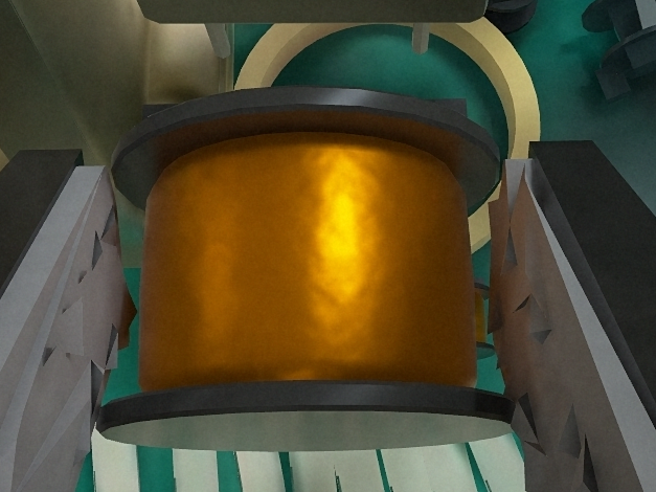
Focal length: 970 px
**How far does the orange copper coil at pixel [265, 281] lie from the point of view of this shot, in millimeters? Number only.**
58

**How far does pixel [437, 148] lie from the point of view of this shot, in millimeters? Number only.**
65

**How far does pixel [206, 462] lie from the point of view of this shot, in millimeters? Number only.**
302

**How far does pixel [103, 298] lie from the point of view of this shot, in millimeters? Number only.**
64

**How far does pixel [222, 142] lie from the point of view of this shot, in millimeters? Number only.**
63

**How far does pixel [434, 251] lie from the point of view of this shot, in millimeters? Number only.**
62

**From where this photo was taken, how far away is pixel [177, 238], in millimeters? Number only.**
62

